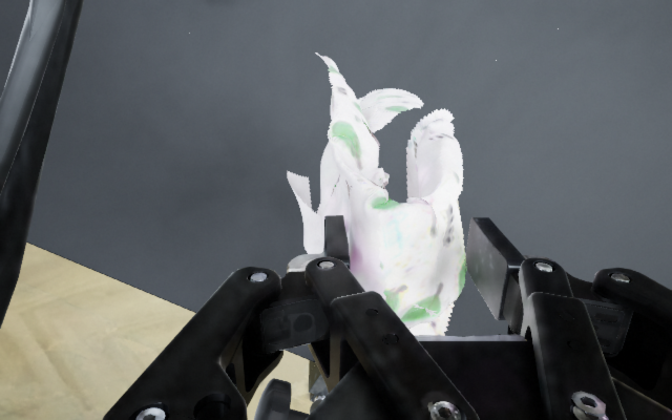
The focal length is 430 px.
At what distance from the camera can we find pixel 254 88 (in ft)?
1.654

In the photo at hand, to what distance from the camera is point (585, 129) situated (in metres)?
0.538

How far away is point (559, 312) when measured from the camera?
0.316ft

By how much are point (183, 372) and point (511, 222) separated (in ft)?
1.850

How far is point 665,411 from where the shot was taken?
0.080 meters

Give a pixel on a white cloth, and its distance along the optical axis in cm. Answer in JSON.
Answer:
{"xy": [379, 228], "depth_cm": 13.7}

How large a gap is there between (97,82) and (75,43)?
44 mm

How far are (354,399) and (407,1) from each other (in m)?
0.482

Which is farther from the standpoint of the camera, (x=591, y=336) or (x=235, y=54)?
(x=235, y=54)

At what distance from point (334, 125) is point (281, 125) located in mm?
365

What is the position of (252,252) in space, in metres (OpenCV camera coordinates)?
(-0.112, 0.057, 0.582)

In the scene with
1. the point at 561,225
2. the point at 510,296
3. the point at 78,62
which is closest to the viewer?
the point at 510,296

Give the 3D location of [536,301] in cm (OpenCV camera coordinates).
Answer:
(4.6, 2.1, 10.0)

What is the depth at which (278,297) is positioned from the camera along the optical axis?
0.384 ft

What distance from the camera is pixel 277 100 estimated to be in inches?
20.08

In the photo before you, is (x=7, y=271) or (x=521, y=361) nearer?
(x=7, y=271)

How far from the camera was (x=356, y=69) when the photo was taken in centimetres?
50.1

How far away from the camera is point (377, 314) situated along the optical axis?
9.4cm
